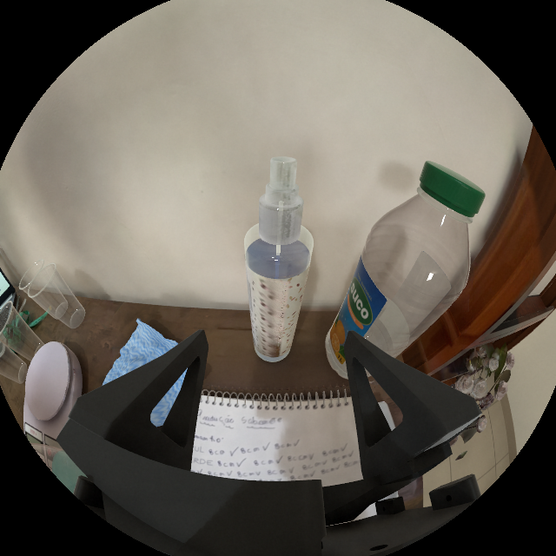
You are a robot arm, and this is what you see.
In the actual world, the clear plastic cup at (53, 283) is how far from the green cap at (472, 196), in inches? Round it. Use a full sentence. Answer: The direct distance between the clear plastic cup at (53, 283) and the green cap at (472, 196) works out to 18 inches.
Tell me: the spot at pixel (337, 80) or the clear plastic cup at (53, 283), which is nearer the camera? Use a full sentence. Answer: In the comparison between the spot at pixel (337, 80) and the clear plastic cup at (53, 283), the closer to the camera is the spot at pixel (337, 80).
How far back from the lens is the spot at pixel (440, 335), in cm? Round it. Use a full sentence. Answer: The spot at pixel (440, 335) appears at a camera distance of 31 centimeters.
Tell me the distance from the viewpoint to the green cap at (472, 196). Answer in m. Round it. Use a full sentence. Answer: The green cap at (472, 196) lies at roughly 0.07 meters from the camera.
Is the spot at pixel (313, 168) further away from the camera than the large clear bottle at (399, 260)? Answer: yes
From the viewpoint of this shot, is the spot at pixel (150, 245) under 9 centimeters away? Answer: no
